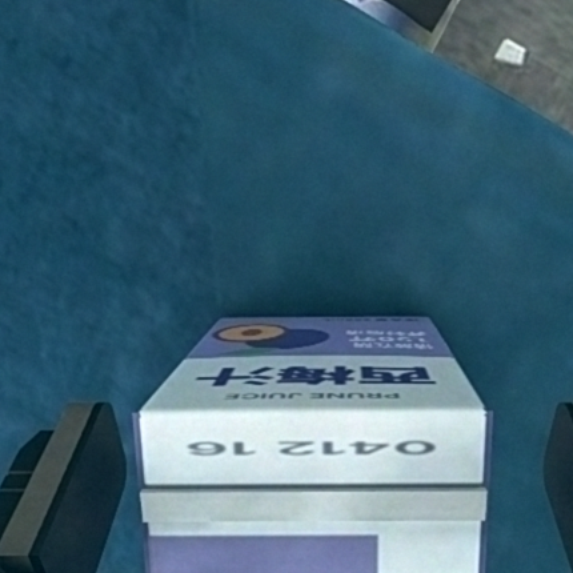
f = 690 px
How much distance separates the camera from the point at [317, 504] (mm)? 119 mm, roughly.
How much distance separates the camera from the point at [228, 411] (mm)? 120 mm, roughly.
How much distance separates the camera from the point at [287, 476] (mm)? 120 mm, roughly.
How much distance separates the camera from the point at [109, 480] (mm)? 131 mm, roughly.
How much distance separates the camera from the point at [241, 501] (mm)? 120 mm, roughly.
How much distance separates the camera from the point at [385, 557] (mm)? 121 mm, roughly.
